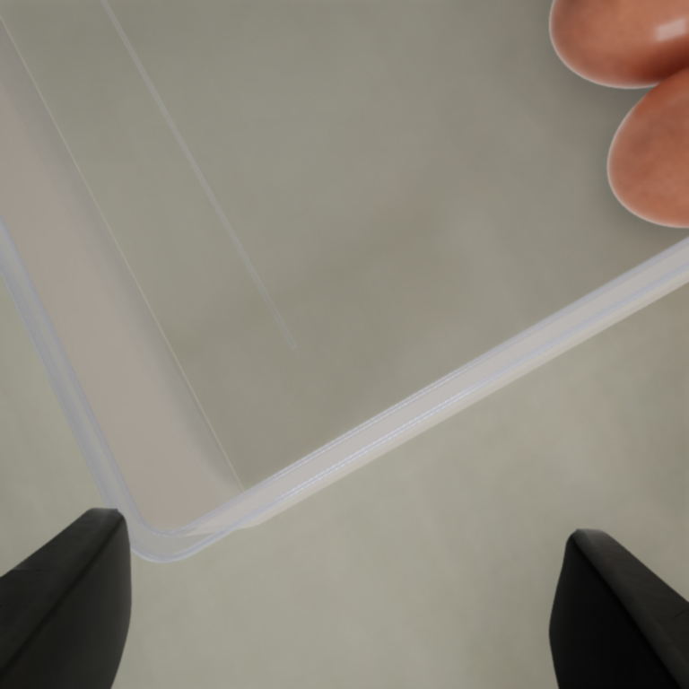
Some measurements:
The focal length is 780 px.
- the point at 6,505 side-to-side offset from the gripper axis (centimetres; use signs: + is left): 10.4
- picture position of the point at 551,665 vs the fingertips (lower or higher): lower
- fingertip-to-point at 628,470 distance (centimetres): 12.3
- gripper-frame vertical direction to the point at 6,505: down
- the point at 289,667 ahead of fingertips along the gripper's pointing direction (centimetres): 7.2
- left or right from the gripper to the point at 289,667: left
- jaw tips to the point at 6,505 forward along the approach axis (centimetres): 10.3
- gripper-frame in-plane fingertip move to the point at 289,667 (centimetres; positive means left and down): 1.6, 8.4
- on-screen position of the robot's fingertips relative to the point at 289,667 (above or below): above
